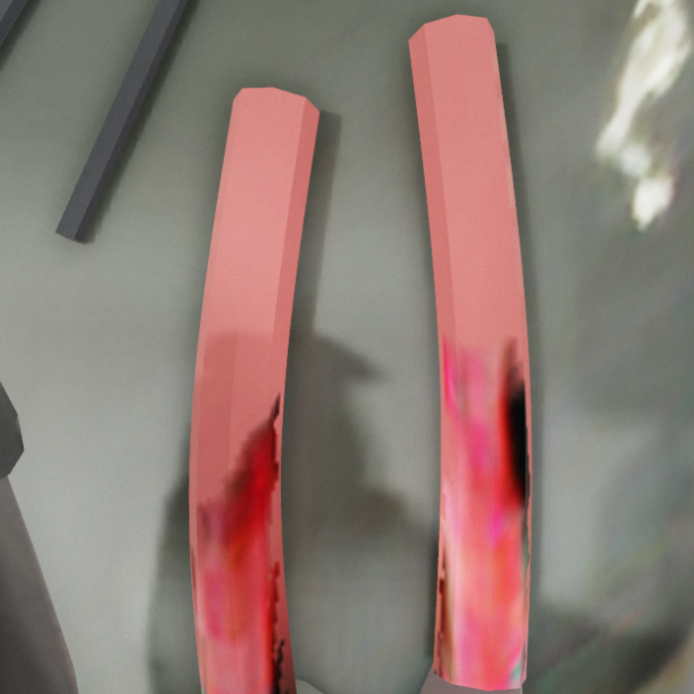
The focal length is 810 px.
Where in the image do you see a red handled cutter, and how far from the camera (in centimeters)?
(451, 108), 12.4 centimeters

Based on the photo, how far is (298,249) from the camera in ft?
0.42

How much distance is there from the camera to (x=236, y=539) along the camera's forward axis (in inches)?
4.60

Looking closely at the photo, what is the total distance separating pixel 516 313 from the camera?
122 millimetres

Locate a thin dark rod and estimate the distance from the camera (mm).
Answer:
[93,177], 133 mm

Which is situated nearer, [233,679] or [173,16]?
[233,679]

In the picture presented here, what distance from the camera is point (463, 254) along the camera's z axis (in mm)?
122

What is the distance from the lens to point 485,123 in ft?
0.41

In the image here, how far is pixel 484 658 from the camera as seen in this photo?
11.5 centimetres

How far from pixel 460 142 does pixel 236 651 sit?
82 millimetres

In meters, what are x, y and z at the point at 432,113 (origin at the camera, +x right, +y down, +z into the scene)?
(0.013, -0.036, 0.126)

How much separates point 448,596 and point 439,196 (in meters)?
0.06

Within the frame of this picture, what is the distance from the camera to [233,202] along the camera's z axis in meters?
0.12

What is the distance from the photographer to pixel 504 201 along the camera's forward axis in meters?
0.12

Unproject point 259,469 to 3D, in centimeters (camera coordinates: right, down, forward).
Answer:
(-1.3, 1.8, 11.9)
